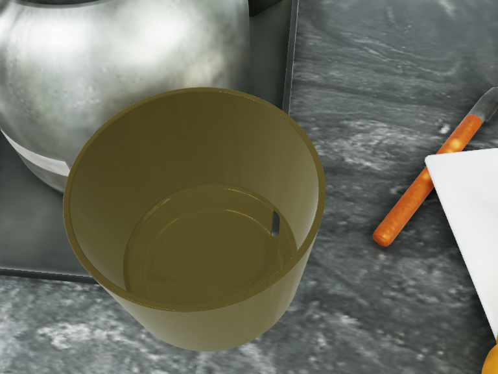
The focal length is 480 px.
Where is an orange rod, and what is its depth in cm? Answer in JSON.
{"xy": [406, 203], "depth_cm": 29.7}
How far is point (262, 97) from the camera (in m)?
0.346
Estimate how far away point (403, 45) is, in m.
0.388
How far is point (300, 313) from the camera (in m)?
0.274
